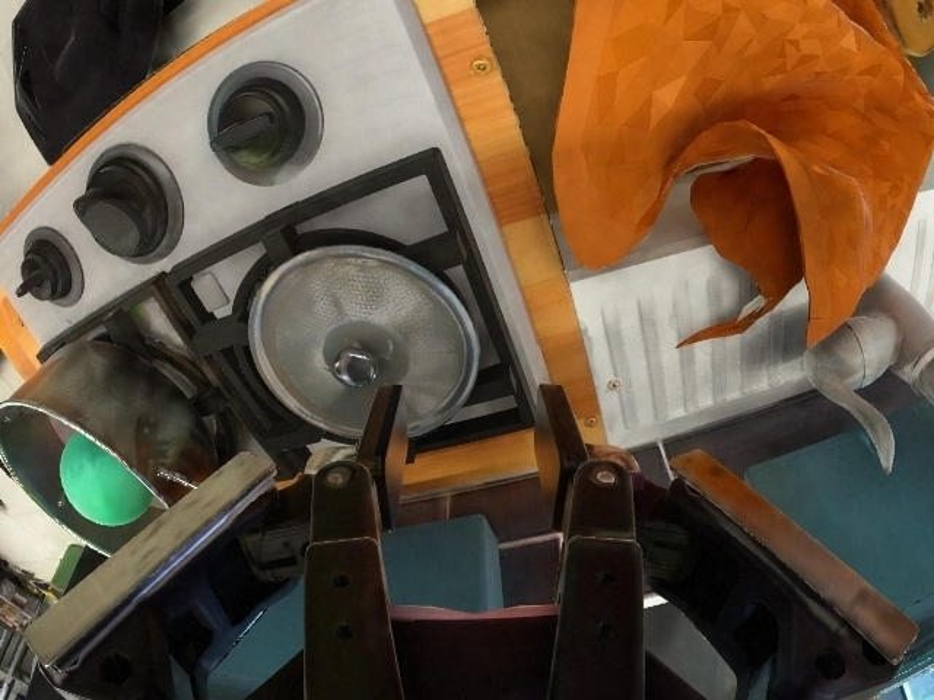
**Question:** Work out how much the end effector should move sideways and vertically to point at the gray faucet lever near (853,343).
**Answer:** right: 17 cm, up: 1 cm

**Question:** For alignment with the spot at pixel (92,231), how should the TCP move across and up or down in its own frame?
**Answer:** left: 16 cm, up: 5 cm

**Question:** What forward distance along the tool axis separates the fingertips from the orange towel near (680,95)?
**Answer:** roughly 5 cm

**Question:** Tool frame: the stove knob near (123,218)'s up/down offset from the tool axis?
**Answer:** up: 5 cm

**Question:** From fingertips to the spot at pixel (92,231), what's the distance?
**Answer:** roughly 18 cm

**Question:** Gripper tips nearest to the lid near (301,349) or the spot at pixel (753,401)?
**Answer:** the lid near (301,349)

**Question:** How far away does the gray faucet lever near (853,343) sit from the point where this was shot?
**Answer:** roughly 16 cm

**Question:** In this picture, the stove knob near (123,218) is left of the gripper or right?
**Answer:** left

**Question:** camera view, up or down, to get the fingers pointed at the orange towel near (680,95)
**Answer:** up

